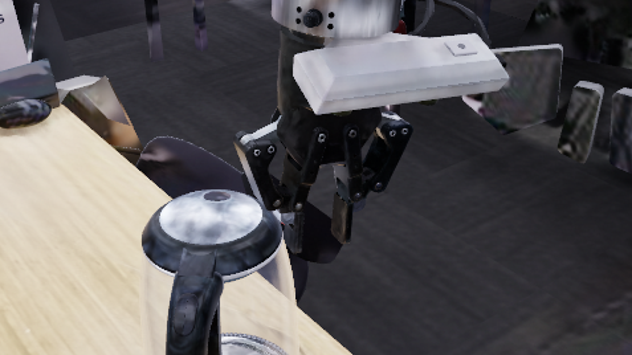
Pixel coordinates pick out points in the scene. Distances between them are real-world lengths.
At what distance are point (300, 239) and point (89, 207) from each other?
642 mm

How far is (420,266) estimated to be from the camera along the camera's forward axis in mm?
2282

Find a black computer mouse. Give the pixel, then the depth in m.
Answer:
(35, 114), 1.384 m

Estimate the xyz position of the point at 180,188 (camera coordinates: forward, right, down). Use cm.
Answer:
(174.0, -29.2, 2.4)

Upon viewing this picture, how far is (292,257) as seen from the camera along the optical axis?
153.1 centimetres

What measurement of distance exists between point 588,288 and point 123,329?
1.58 meters

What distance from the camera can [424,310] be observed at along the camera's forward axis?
6.953 feet

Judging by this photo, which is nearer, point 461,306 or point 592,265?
point 461,306

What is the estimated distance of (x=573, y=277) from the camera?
2.24 m

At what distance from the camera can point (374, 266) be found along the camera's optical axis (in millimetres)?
2281

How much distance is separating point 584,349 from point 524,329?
0.488 ft

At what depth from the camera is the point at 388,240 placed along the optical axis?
2392 mm

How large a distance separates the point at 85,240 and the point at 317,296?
3.724 feet

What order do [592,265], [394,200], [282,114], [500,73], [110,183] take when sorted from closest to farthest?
[500,73], [282,114], [110,183], [592,265], [394,200]

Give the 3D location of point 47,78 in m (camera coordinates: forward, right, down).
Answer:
(1.486, -0.499, -0.183)

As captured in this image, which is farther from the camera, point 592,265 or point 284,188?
point 592,265

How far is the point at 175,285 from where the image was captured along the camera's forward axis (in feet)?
2.14

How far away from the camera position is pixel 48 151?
4.344ft
